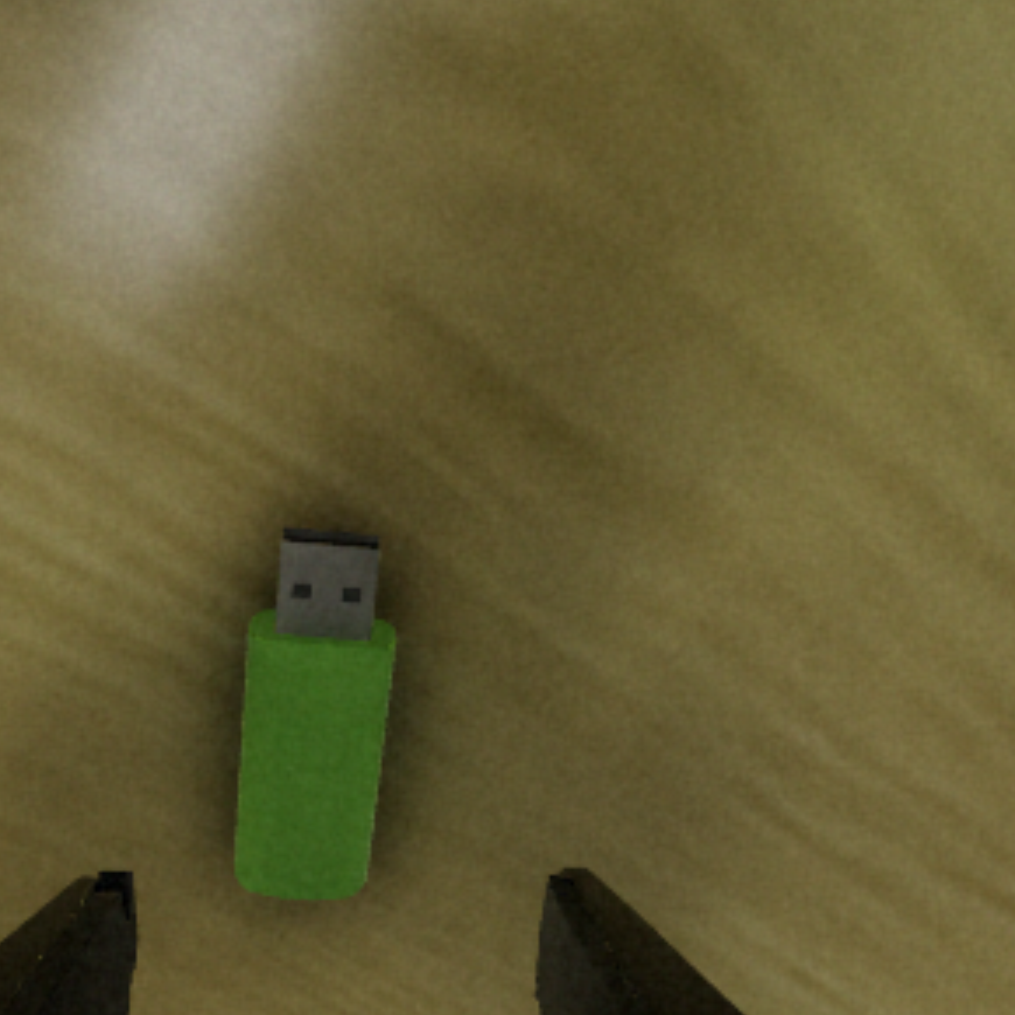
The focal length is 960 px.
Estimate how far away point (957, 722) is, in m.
0.135
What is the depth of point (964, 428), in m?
0.119
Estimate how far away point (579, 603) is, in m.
0.126
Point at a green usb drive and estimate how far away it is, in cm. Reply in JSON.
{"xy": [299, 712], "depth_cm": 12.0}
